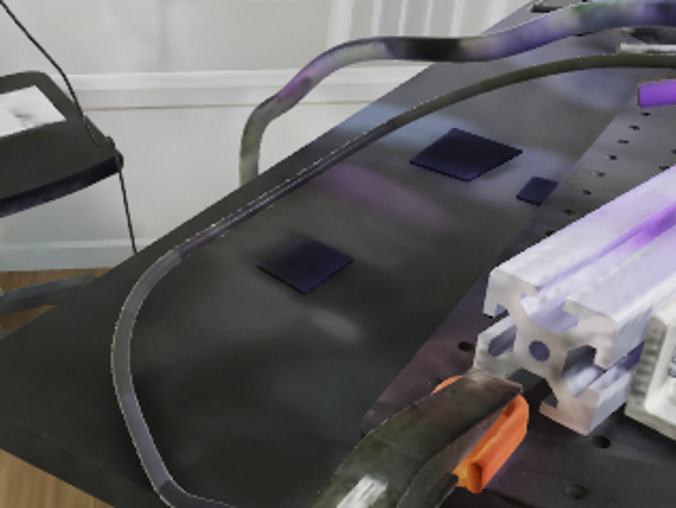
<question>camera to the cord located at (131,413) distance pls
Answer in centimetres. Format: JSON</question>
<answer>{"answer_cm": 26.0}</answer>
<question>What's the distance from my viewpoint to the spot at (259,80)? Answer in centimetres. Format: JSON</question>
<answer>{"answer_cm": 173.0}</answer>
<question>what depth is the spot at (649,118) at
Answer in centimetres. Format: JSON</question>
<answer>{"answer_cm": 53.1}</answer>
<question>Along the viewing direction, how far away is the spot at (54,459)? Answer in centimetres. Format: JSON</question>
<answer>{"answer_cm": 27.4}</answer>
